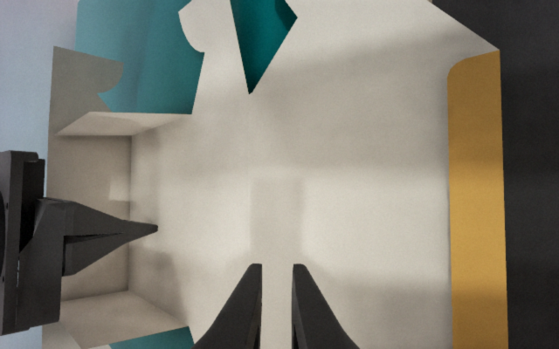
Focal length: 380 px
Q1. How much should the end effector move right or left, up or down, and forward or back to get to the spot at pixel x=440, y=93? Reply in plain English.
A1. 64 mm to the right, 30 mm up and 72 mm forward in the gripper frame.

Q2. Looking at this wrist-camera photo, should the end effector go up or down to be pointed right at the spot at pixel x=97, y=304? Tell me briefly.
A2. Needs to go down.

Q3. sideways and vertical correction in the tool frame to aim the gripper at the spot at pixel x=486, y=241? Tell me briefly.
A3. Go 76 mm to the right and 13 mm down.

